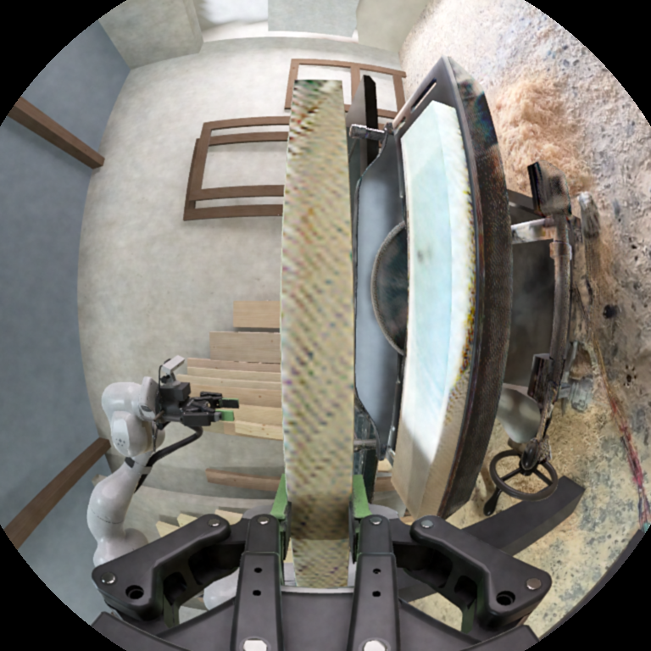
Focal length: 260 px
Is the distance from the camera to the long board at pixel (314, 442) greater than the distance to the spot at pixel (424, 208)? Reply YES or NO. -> NO
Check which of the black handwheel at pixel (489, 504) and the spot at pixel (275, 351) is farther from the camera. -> My answer is the spot at pixel (275, 351).
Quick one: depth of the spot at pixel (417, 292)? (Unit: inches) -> Its depth is about 10.7 in.
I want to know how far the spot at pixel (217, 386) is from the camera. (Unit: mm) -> Estimated at 1855 mm.
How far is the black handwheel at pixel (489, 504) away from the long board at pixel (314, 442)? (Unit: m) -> They're about 0.535 m apart.
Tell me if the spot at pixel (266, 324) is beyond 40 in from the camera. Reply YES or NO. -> YES
